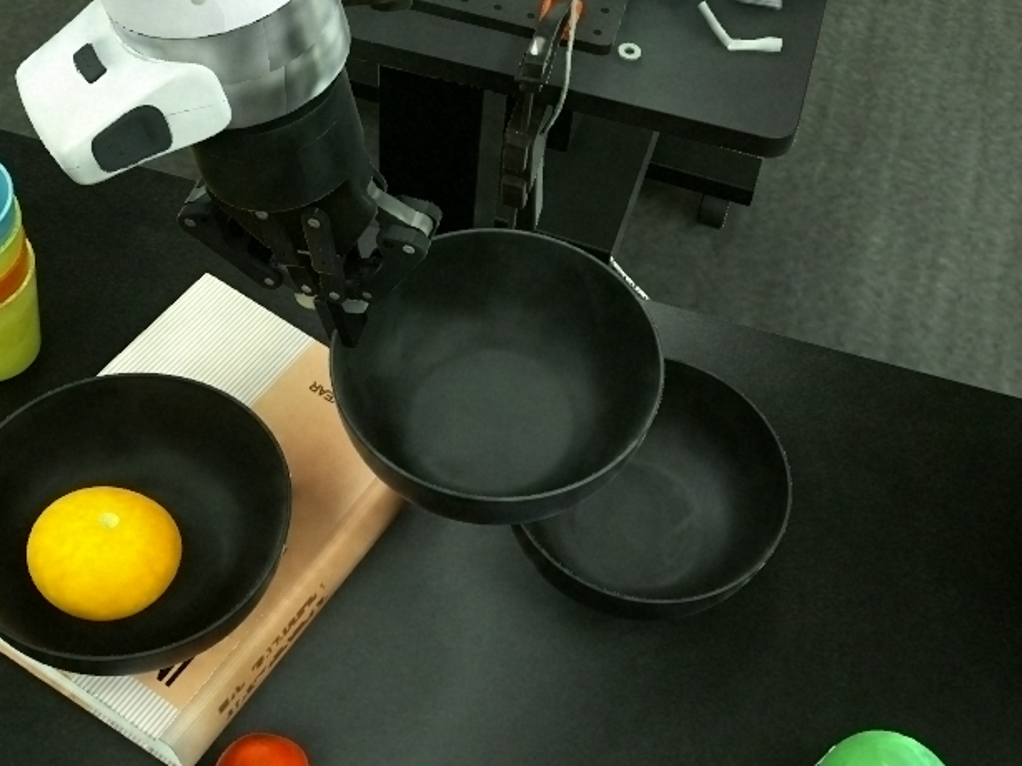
The yellow rounded fruit near (130,552) lies at roughly 69.7 cm from the camera.
A grasp on the yellow rounded fruit near (130,552) requires a jaw opening of about 7.5 cm.
The black bowl near (566,353) appears at a camera distance of 77.1 cm.
